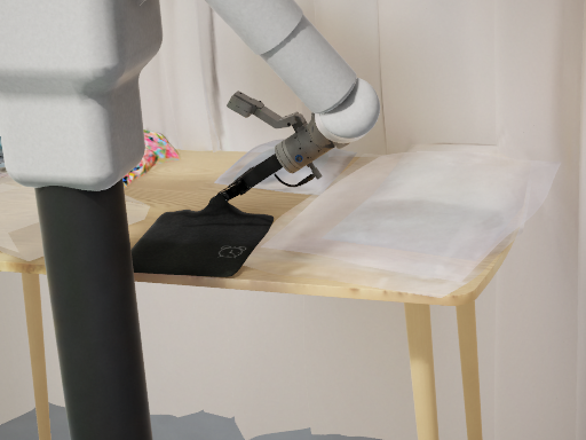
Is the point at column 166, row 232 less than 3m from the camera? True or false?
true
Is the black folded garment at column 205, row 240 less than 4.9m from the camera? True or false?
true
Is the point at column 37, row 107 less than 1.1m from the camera? True or false?
false
Is the point at column 99, row 24 less than 0.9m from the camera? True or false?
false
